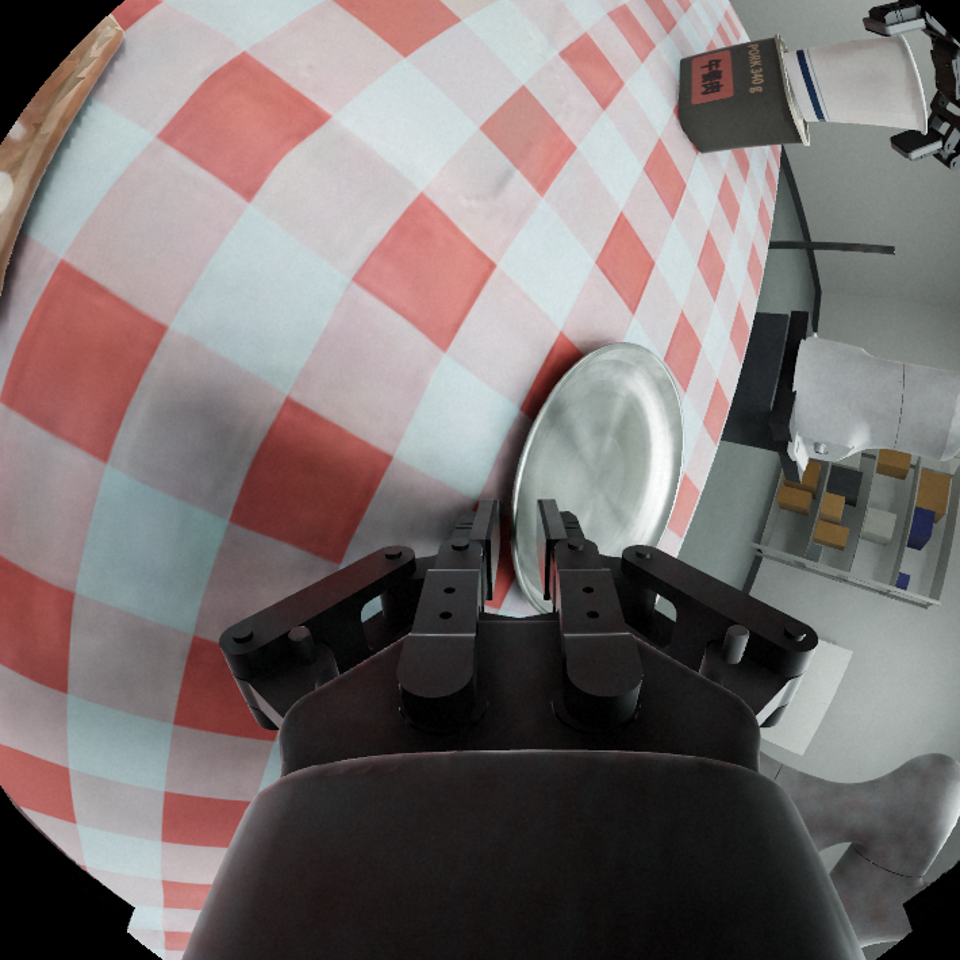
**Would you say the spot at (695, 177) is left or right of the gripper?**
right

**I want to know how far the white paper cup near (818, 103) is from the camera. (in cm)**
14.2 centimeters

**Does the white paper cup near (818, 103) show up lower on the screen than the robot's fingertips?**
no

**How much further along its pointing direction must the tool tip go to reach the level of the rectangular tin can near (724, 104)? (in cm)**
9.1 centimeters

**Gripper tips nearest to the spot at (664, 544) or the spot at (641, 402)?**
the spot at (641, 402)

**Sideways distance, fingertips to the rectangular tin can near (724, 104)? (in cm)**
right 13.2 centimeters

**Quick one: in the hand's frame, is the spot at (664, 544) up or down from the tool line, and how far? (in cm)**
down 6.8 centimeters

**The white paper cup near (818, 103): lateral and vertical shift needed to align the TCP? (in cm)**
right 18.7 centimeters, then up 24.2 centimeters

